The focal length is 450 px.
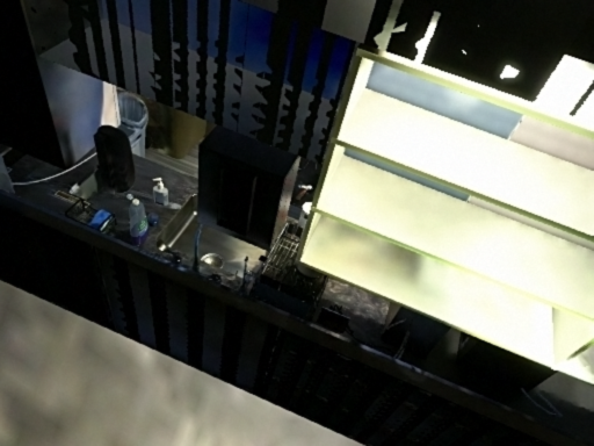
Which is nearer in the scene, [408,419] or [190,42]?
[190,42]

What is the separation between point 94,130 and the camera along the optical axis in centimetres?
185.2

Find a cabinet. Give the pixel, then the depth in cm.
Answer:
(398,264), 173.9 cm

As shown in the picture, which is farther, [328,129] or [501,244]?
[501,244]

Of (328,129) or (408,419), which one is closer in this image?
(328,129)

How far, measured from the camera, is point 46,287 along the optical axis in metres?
2.687

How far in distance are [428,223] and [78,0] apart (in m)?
1.229

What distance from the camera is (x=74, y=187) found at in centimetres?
234.8

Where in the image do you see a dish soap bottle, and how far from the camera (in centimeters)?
(140, 232), 210.2 centimeters

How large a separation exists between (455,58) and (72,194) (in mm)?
1985

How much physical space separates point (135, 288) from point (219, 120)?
4.222 ft

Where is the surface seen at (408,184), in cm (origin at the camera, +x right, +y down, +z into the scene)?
(40.0, -13.9, 162.0)

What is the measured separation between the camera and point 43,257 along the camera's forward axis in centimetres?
242.6

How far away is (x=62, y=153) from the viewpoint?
5.634ft

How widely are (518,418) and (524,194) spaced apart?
3.593 feet

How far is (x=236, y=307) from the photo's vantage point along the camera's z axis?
2.034m

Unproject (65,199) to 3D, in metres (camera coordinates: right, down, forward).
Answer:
(-1.158, -0.119, 2.266)

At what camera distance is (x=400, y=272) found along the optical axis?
1.714 m

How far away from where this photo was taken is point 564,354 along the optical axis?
152.5 cm
